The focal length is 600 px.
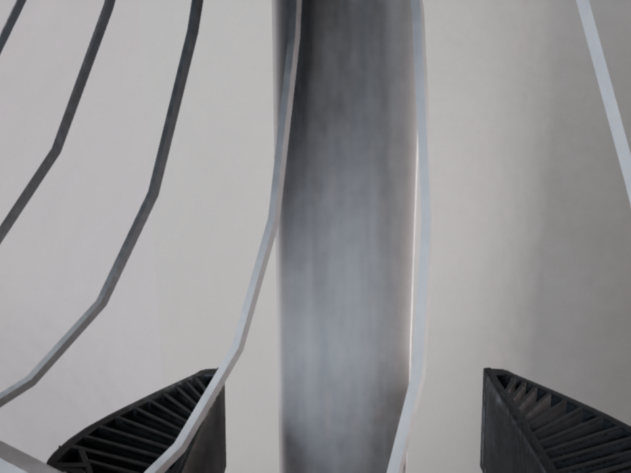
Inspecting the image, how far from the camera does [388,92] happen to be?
11.7 centimetres

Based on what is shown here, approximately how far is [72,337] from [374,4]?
0.279 ft

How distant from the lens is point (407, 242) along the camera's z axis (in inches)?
5.07

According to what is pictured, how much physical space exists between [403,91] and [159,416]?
0.083 meters

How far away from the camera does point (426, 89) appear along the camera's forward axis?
0.320 ft

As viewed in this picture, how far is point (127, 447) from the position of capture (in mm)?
111

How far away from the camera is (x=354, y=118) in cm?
11.6

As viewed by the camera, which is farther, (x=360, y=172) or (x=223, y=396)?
(x=223, y=396)

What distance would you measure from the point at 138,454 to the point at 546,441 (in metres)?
0.075

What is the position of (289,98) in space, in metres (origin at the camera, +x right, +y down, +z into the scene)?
(-0.005, -0.025, 0.110)

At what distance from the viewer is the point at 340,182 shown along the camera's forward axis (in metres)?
0.119

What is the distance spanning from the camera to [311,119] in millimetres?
118

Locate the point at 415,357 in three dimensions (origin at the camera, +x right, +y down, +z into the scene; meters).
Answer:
(0.015, 0.018, 0.089)

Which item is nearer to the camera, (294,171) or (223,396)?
(294,171)

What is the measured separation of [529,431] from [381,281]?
41mm

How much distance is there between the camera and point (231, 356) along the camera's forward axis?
0.339 ft

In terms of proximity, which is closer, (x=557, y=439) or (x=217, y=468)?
(x=557, y=439)

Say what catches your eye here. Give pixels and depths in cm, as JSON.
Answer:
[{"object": "standing fan", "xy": [325, 176], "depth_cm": 12.0}]
